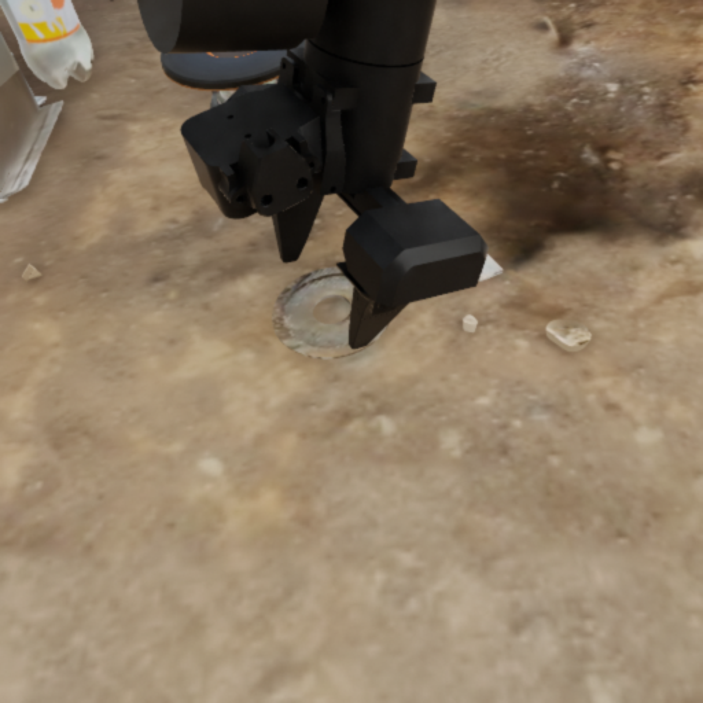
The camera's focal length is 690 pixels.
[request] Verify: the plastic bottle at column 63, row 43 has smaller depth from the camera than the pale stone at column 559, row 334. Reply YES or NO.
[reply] NO
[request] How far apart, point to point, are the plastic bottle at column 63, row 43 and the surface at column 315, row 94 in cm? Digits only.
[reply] 42.1
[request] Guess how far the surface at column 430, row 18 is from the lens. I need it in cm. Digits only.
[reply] 31.1
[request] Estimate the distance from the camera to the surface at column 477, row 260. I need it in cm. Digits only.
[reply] 32.7
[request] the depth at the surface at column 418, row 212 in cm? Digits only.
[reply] 33.1
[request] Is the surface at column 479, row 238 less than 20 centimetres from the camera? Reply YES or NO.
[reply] NO
